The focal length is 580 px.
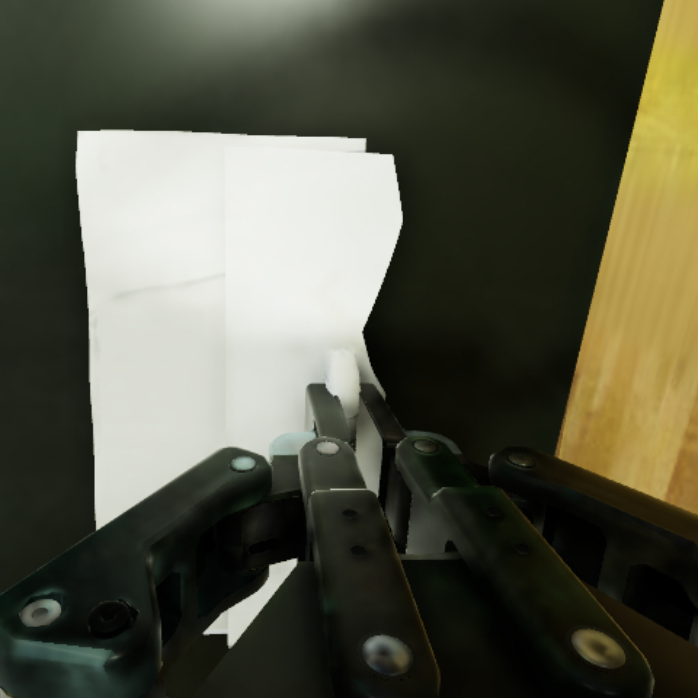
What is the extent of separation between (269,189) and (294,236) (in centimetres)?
1.4

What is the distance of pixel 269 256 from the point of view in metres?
0.161

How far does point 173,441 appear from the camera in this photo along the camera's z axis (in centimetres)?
18.0

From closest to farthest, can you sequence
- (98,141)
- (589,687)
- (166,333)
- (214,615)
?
(589,687) < (214,615) < (98,141) < (166,333)

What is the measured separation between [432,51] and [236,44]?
0.054 m

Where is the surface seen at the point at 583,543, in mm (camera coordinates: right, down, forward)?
(46, 38, 128)

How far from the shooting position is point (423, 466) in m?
0.123

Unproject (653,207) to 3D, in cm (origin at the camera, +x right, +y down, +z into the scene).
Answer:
(48.0, -23.2, 99.8)

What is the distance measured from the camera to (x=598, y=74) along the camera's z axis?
170 millimetres

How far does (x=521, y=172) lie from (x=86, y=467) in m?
0.160

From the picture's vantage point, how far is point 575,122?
6.82 inches

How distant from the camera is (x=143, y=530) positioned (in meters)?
0.095

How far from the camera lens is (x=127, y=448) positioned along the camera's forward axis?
177 millimetres

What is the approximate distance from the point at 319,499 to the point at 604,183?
136 mm

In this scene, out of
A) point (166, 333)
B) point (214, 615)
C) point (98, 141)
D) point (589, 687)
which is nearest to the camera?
point (589, 687)

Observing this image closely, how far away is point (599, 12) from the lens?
164 mm

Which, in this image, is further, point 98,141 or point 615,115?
point 615,115

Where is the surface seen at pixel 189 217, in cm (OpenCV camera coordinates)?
(-4.5, -3.7, 15.7)

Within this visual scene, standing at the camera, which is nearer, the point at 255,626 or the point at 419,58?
the point at 255,626

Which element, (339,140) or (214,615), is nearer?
(214,615)

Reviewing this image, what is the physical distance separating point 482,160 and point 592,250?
0.046 metres

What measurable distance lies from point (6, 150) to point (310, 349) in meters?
0.100

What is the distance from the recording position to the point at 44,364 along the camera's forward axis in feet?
0.542
